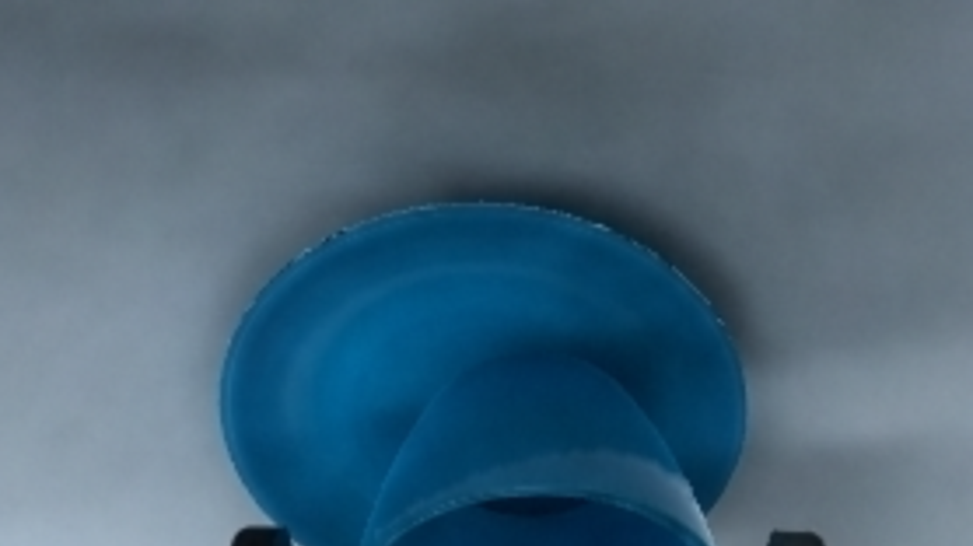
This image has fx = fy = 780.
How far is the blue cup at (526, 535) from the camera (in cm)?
11.3
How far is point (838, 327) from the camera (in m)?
0.144
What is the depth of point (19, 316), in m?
0.144
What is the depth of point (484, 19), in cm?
11.3
